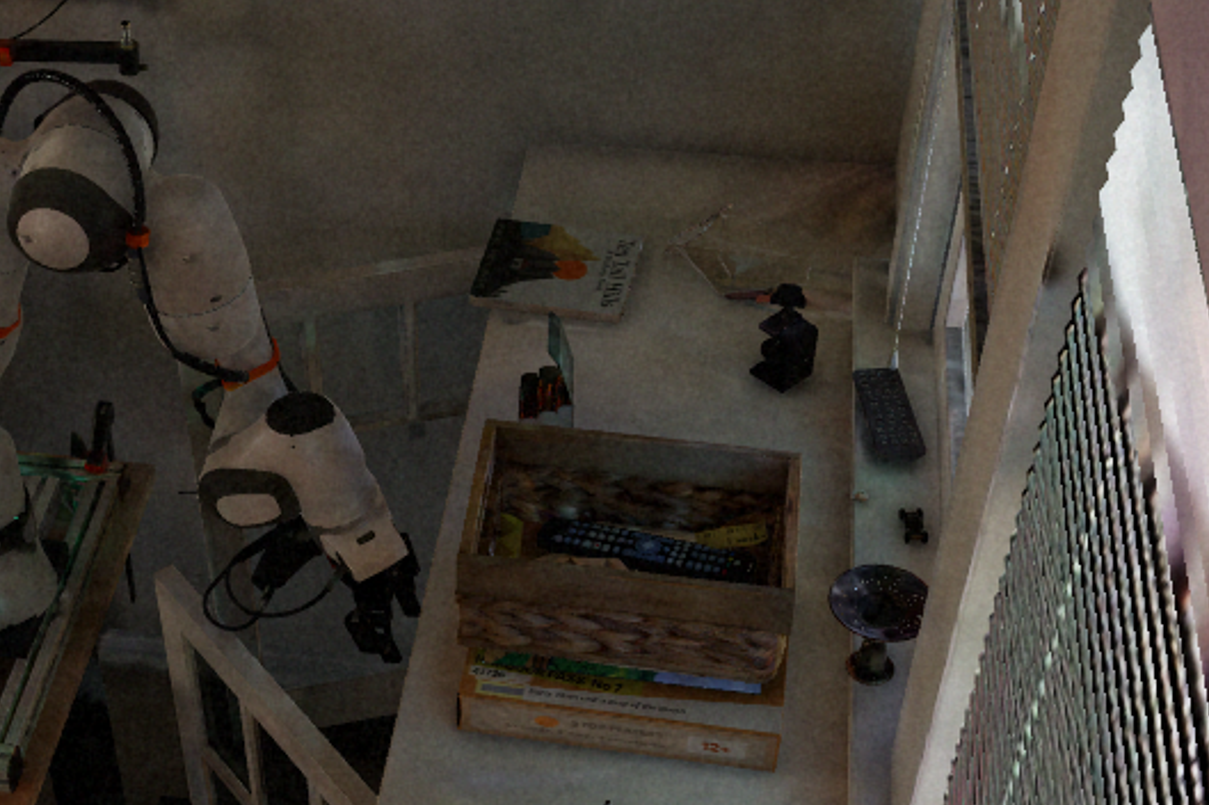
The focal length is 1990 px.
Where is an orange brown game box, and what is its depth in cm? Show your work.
Pixel: (659, 748)
Edges: (457, 716), (776, 759)
Size in the image = √((776 − 457)² + (759 − 716)²) = 322 px
Physical size ≈ 29.5 cm
Depth = focal length × physical size / size in the image = 1990 × 29.5 / 322 = 182.3 cm
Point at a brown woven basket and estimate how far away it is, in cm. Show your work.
Pixel: (615, 632)
Edges: (462, 533), (797, 570)
Size in the image = √((797 − 462)² + (570 − 533)²) = 337 px
Physical size ≈ 30.0 cm
Depth = focal length × physical size / size in the image = 1990 × 30.0 / 337 = 177.2 cm
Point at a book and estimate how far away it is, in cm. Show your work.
Pixel: (572, 280)
Edges: (480, 261), (632, 280)
Size in the image = √((632 − 480)² + (280 − 261)²) = 153 px
Physical size ≈ 18.4 cm
Depth = focal length × physical size / size in the image = 1990 × 18.4 / 153 = 239.3 cm
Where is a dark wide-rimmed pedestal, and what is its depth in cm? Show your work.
Pixel: (881, 630)
Edges: (858, 681), (884, 565)
Size in the image = √((884 − 858)² + (681 − 565)²) = 119 px
Physical size ≈ 11.0 cm
Depth = focal length × physical size / size in the image = 1990 × 11.0 / 119 = 183.9 cm
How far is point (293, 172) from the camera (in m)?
2.700
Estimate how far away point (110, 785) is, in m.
2.604
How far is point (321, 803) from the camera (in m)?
2.060
